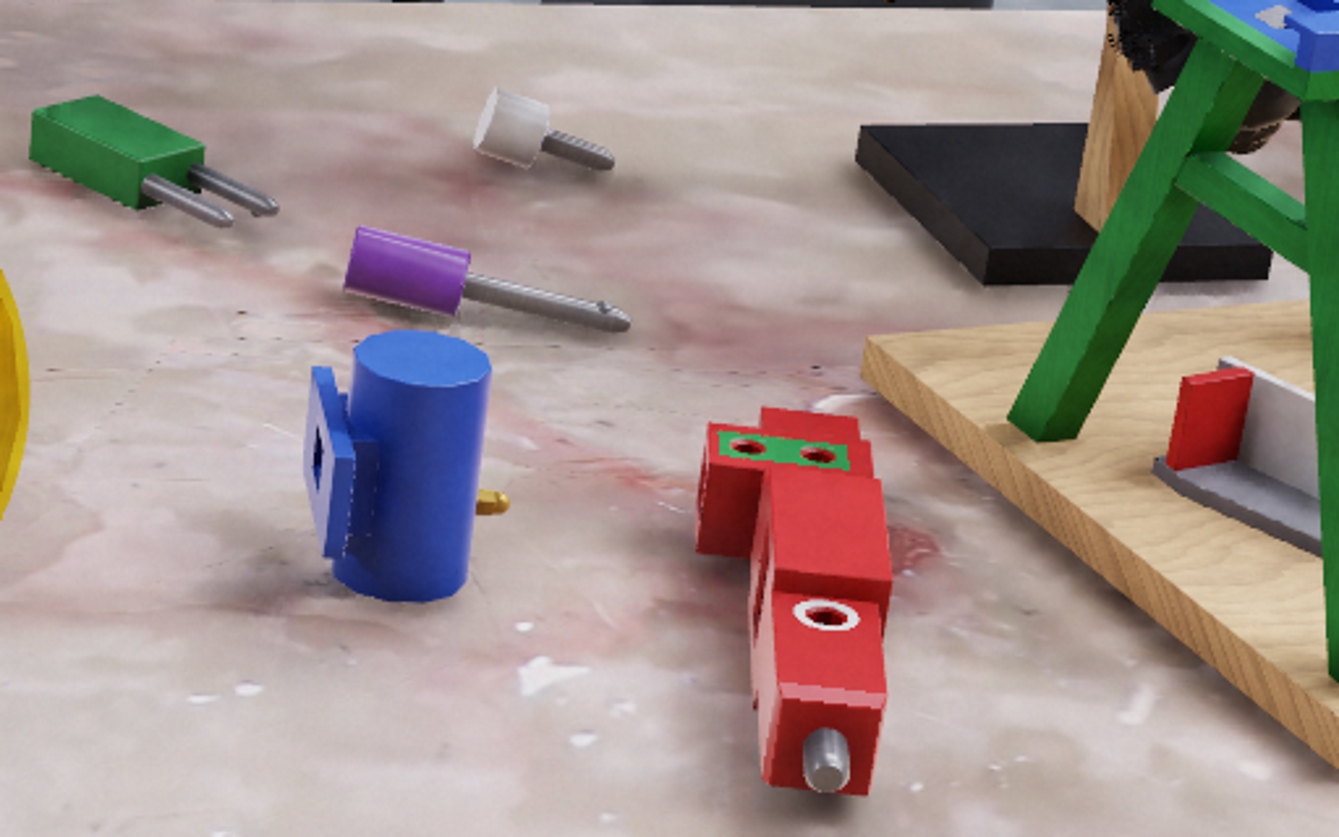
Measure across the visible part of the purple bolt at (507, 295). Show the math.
Physical size ≈ 6.4 cm
Edges: (350, 258), (630, 324)
Apparent size = sqrt((630 - 350)^2 + (324 - 258)^2) = 288 px
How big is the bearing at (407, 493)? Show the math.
Physical size ≈ 5.2 cm
Edges: (385, 332), (422, 604)
Apparent size = sqrt((422 - 385)^2 + (604 - 332)^2) = 275 px
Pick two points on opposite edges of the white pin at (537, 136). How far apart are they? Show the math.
Physical size ≈ 3.4 cm
Edges: (481, 117), (614, 164)
Apparent size = sqrt((614 - 481)^2 + (164 - 117)^2) = 141 px
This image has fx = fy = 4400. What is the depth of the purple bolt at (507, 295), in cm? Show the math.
Depth = focal length * physical size / apparent size = 4400 * 6.4 / 288 = 97.8 cm
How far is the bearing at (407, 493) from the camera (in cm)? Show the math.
Depth = focal length * physical size / apparent size = 4400 * 5.2 / 275 = 83.2 cm
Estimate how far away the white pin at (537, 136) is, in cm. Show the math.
Depth = focal length * physical size / apparent size = 4400 * 3.4 / 141 = 106.1 cm
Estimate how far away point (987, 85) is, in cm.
117.0
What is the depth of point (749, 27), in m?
1.19
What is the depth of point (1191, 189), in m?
0.87
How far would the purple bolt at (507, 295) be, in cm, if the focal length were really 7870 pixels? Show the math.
Depth = focal length * physical size / apparent size = 7870 * 6.4 / 288 = 174.9 cm
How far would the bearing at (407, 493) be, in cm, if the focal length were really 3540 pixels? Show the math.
Depth = focal length * physical size / apparent size = 3540 * 5.2 / 275 = 66.9 cm
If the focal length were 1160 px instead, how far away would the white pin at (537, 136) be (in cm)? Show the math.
Depth = focal length * physical size / apparent size = 1160 * 3.4 / 141 = 28.0 cm
